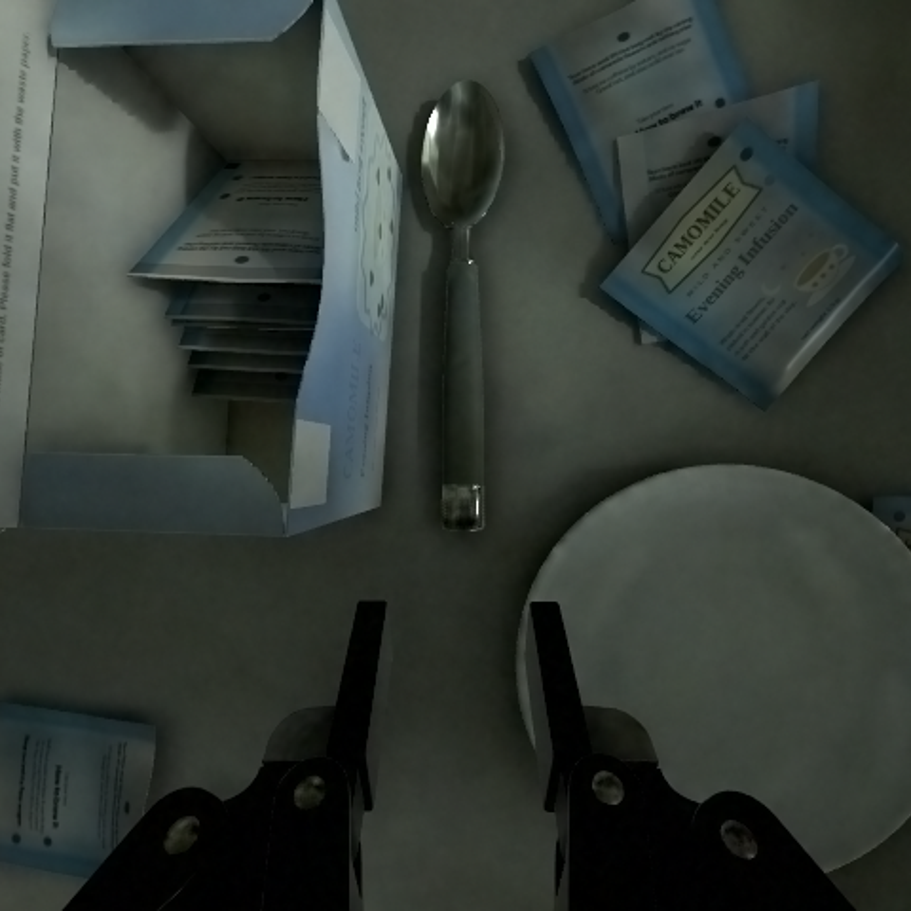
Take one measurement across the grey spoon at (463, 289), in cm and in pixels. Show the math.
Physical span: about 16.6 cm
Endpoints: (463, 79), (463, 530)
Span in the image = 530 - 79 = 451 px
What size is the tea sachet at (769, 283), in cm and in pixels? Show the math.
Physical span: about 7.2 cm
Endpoints: (673, 201), (831, 336)
Span in the image = sqrt((831 - 673)^2 + (336 - 201)^2) = 208 px
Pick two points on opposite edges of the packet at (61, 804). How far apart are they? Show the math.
Physical span: about 6.6 cm
Endpoints: (51, 872), (76, 713)
Span in the image = sqrt((76 - 51)^2 + (872 - 713)^2) = 161 px
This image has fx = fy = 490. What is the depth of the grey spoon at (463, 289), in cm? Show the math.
Depth = focal length * physical span / span in the image = 490 * 16.6 / 451 = 18.0 cm
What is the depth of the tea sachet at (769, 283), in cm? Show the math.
Depth = focal length * physical span / span in the image = 490 * 7.2 / 208 = 17.0 cm
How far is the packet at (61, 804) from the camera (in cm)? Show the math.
Depth = focal length * physical span / span in the image = 490 * 6.6 / 161 = 20.1 cm
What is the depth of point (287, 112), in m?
0.158
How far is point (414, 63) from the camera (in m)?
0.193
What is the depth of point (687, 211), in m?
0.172
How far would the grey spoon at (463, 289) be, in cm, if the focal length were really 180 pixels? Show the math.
Depth = focal length * physical span / span in the image = 180 * 16.6 / 451 = 6.6 cm
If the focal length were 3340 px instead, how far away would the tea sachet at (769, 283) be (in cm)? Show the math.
Depth = focal length * physical span / span in the image = 3340 * 7.2 / 208 = 115.6 cm
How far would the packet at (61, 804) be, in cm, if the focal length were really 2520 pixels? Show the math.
Depth = focal length * physical span / span in the image = 2520 * 6.6 / 161 = 103.3 cm
